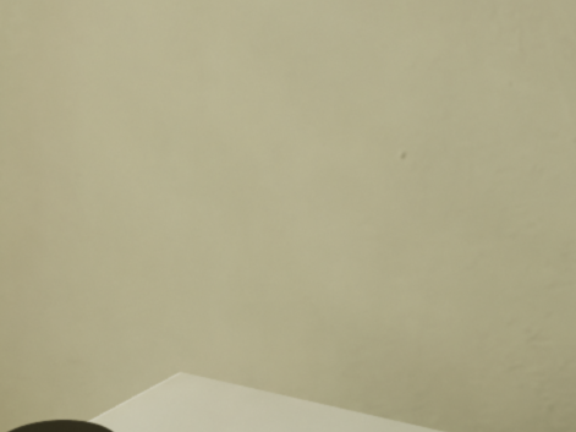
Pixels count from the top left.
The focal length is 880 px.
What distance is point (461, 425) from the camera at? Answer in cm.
Its depth is about 67.3 cm.
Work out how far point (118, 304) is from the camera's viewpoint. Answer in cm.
Depth: 86.6 cm.
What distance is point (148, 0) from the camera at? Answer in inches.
The camera is 31.5 in from point (148, 0).
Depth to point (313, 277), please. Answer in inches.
I'd say 28.9 in.
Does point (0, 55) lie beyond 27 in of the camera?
Yes.
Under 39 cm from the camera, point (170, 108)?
No.
